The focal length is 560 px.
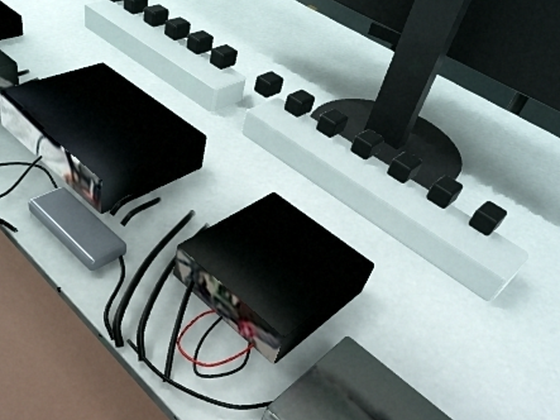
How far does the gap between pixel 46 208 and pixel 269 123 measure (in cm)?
27.8

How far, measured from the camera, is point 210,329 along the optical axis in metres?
0.453

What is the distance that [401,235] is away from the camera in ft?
1.974

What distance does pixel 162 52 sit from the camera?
740 mm

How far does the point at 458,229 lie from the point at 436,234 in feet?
0.093

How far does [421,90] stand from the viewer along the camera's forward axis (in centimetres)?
67.2

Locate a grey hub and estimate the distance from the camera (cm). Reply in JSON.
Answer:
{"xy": [63, 220], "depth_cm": 49.5}

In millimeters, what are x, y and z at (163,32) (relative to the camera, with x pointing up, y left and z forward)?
(246, 163, 786)

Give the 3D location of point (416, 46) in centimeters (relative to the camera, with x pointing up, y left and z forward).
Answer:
(18.0, -14.8, 65.7)

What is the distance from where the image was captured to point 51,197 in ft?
1.684

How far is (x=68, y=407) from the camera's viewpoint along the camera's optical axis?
37.3 cm

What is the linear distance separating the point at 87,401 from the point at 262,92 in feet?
1.447

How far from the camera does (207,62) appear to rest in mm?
746

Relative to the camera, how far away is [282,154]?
26.22 inches

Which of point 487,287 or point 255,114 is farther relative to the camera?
point 255,114

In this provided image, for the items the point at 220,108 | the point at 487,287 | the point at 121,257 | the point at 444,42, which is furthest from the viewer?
the point at 220,108

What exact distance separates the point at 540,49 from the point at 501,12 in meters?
0.055
